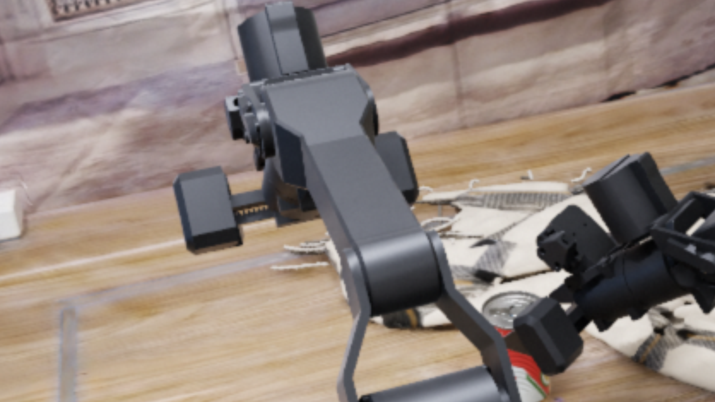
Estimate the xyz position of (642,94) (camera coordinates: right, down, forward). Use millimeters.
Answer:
(463, -173, 1800)

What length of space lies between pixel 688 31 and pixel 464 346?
2.653ft

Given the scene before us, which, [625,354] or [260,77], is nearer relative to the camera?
[260,77]

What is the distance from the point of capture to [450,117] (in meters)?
1.730

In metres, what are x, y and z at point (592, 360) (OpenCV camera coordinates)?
(0.253, 0.171, 1.192)

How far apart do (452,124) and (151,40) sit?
483 mm

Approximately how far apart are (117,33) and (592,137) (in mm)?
704

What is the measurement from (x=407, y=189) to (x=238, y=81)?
2.473ft

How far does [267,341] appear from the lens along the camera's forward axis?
1292 mm

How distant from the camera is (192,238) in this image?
85.4cm

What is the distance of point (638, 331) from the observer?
1199 mm

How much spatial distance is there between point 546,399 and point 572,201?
0.325 m

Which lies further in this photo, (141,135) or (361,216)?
(141,135)

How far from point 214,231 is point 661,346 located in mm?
546

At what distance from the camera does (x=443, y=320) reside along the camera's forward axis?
1260mm

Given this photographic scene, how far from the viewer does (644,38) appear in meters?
1.750

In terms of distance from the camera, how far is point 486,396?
1.752 ft

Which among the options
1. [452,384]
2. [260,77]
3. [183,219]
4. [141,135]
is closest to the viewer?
[452,384]

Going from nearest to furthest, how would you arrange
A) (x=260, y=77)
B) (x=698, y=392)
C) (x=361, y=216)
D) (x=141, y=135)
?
(x=361, y=216) → (x=260, y=77) → (x=698, y=392) → (x=141, y=135)

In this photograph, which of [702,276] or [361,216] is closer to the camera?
[361,216]

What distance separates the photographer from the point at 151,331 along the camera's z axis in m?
1.338

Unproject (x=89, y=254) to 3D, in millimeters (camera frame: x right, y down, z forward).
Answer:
(-357, 71, 1520)

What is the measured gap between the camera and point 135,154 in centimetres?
163.2
